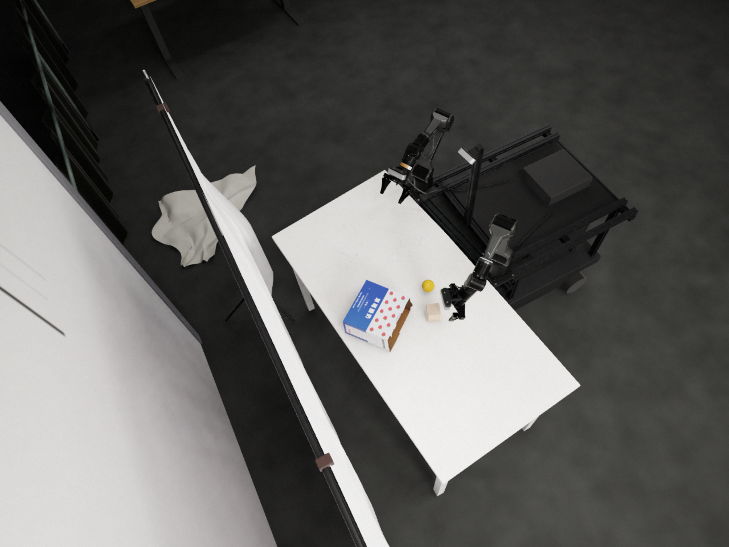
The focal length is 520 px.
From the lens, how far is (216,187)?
12.488ft

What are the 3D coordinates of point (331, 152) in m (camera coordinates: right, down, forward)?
(-0.247, -0.914, 3.916)

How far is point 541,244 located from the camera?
97.81 inches

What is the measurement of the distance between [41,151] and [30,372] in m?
1.082

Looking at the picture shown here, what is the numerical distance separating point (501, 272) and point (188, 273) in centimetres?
210.2

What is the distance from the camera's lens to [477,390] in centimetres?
215.1

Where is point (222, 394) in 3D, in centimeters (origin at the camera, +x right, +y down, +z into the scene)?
(-82.0, 70.1, 300.5)

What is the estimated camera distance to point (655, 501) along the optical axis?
2562 mm

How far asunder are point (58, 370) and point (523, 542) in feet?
7.398

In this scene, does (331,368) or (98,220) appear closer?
(98,220)

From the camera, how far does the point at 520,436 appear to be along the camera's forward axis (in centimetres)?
276.7

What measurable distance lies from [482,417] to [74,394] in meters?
1.479

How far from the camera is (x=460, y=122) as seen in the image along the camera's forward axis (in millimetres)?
3979

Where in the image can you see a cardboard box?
[372, 307]

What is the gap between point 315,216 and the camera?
105.22 inches

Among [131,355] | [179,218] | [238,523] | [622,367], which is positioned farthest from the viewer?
[179,218]

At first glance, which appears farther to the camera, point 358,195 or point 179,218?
point 179,218

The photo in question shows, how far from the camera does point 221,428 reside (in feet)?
8.609
